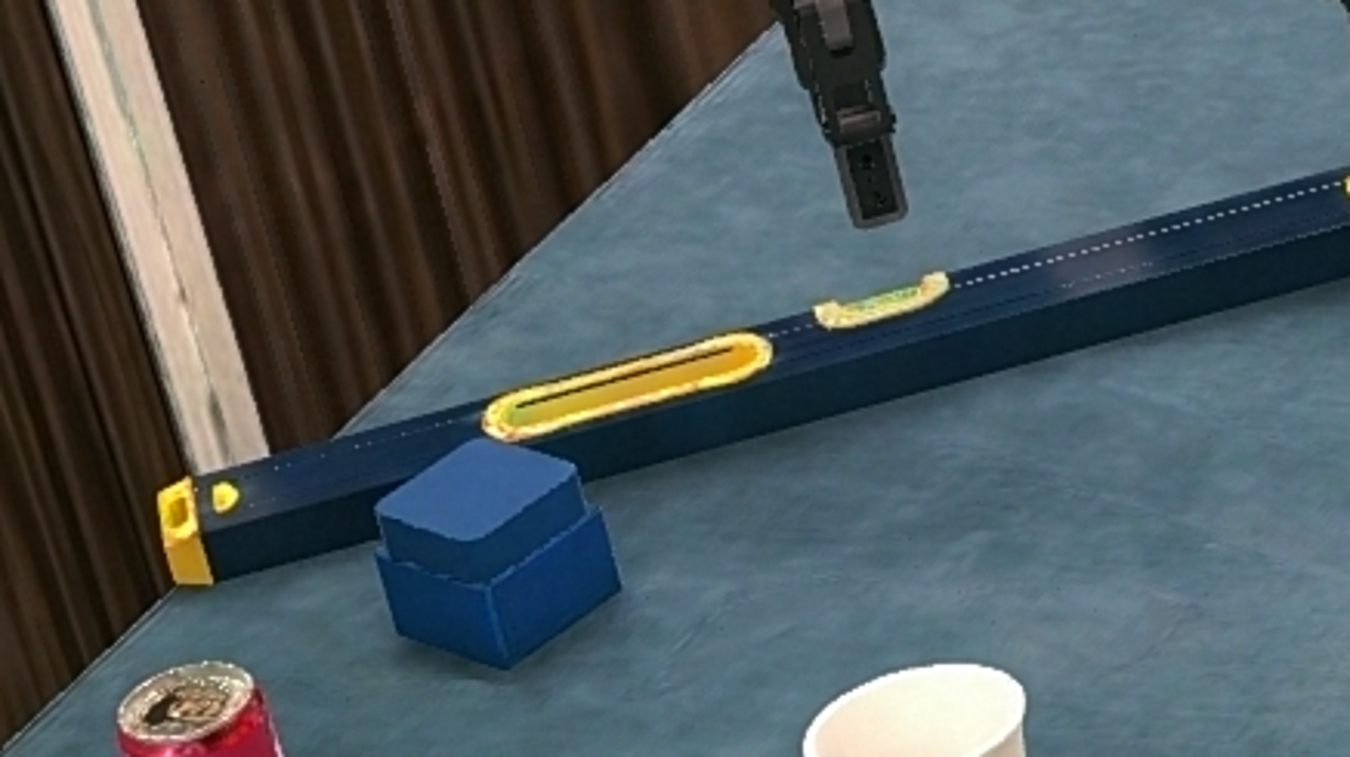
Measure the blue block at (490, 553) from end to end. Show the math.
True size ≈ 9.0 cm
Opposite edges: (392, 619), (583, 492)
Apparent size = sqrt((583 - 392)^2 + (619 - 492)^2) = 229 px
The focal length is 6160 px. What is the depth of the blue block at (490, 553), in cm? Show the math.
Distance = focal length * true size / apparent size = 6160 * 9.0 / 229 = 242.1 cm
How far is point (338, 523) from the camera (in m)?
2.362
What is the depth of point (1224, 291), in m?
2.388
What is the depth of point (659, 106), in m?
3.109
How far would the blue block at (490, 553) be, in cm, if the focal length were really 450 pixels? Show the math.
Distance = focal length * true size / apparent size = 450 * 9.0 / 229 = 17.7 cm
